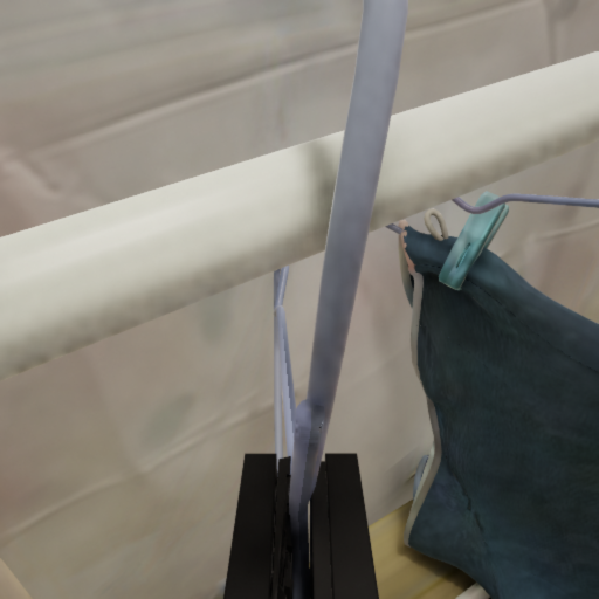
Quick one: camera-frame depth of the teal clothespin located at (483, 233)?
~328 millimeters
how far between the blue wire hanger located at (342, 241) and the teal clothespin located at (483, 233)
~294 millimeters
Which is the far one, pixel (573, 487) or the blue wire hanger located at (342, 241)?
pixel (573, 487)
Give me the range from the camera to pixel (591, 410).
~332 millimeters
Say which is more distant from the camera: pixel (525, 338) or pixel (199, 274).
pixel (525, 338)
